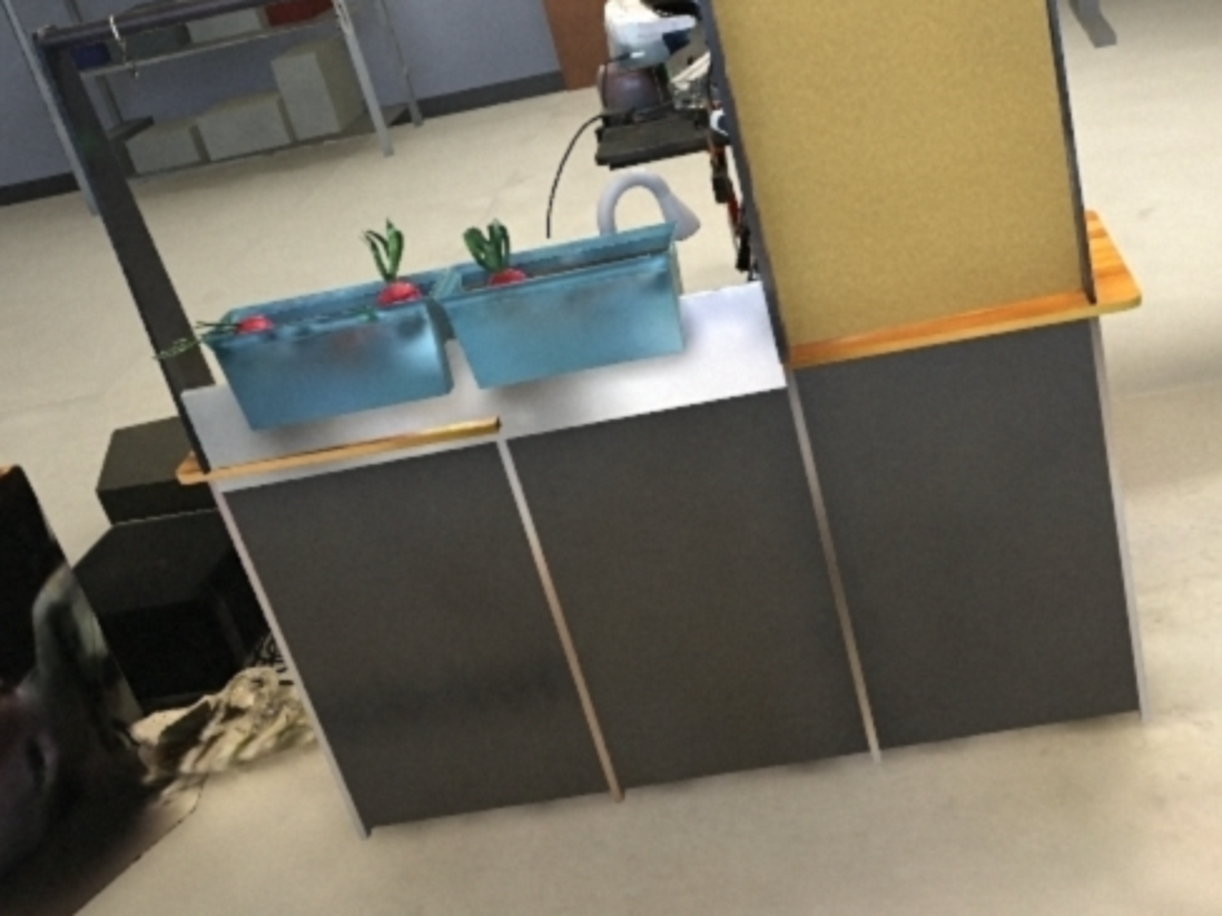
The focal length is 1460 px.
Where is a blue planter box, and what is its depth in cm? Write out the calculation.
Location: (608, 297)
Edges: (454, 330), (682, 285)
Size in pixels = sqrt((682 - 454)**2 + (330 - 285)**2) = 232 px
Physical size ~ 25.0 cm
Depth = focal length * physical size / size in pixels = 1460 * 25.0 / 232 = 157.3 cm
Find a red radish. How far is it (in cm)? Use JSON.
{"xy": [495, 259], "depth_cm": 155.7}
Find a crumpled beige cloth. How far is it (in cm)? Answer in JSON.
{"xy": [229, 731], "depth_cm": 215.6}
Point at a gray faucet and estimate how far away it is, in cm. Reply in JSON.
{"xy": [605, 224], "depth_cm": 162.5}
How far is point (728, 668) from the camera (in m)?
1.794
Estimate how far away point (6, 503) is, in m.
2.054
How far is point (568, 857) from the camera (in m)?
1.818
